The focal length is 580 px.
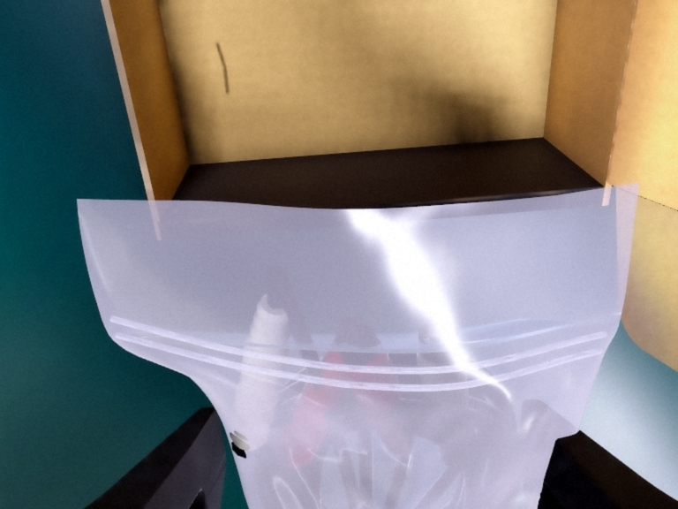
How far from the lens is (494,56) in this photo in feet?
0.446

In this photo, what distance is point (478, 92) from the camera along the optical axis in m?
0.139

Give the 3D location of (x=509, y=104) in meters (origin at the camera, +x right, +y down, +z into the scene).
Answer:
(0.041, -0.036, 0.141)

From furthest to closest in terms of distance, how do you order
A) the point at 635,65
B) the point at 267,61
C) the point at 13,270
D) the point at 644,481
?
the point at 13,270
the point at 267,61
the point at 635,65
the point at 644,481

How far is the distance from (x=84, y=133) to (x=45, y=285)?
47mm

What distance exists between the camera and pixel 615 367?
185 mm

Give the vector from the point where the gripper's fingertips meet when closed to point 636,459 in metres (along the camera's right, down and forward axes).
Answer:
(0.099, 0.039, 0.094)

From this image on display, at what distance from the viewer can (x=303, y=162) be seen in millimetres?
141

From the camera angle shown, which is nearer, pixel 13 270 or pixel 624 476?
pixel 624 476

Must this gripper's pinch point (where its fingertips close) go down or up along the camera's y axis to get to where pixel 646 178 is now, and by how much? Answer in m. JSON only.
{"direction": "up", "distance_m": 0.047}

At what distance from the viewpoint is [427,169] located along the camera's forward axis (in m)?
0.131

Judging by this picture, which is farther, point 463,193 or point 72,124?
point 72,124

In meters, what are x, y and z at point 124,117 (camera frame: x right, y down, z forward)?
(-0.052, -0.033, 0.140)

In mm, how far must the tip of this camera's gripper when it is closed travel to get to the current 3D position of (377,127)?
71

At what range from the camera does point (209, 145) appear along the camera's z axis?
142 millimetres

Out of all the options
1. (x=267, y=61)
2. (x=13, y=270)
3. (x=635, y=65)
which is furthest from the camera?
(x=13, y=270)

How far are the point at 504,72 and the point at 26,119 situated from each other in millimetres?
114

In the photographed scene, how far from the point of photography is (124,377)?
177 mm

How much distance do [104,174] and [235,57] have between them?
4.5cm

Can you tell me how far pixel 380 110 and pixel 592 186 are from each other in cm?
5.2

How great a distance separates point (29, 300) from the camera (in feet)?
0.533

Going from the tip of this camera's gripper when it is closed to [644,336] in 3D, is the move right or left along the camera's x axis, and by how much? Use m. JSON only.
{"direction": "right", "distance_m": 0.054}

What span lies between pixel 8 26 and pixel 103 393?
106mm

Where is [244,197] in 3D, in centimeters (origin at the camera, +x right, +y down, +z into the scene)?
(-2.0, -1.2, 12.3)

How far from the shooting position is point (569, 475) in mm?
85

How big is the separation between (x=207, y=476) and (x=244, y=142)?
7.8 cm

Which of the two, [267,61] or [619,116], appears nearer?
[619,116]
